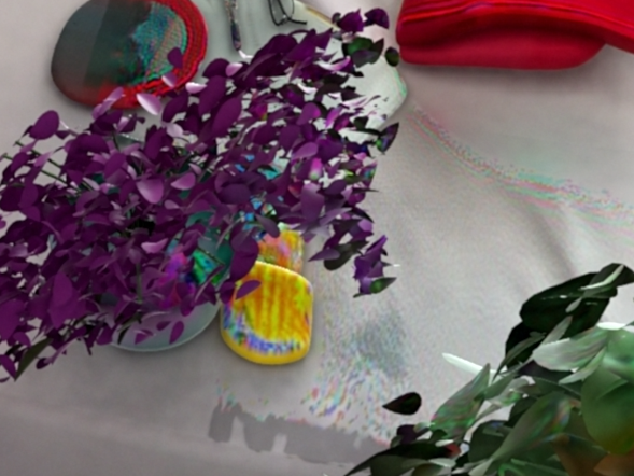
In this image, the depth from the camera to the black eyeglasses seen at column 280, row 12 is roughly 5.2 feet.
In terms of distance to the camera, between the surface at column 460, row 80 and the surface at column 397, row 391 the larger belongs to the surface at column 460, row 80.
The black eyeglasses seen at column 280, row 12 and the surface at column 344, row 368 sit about 1.5 feet from each other.
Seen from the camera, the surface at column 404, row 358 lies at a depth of 4.5 feet.
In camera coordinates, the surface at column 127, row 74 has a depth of 5.0 feet.
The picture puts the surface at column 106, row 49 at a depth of 5.1 feet.
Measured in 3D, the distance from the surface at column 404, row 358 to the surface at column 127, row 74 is 1.5 feet.
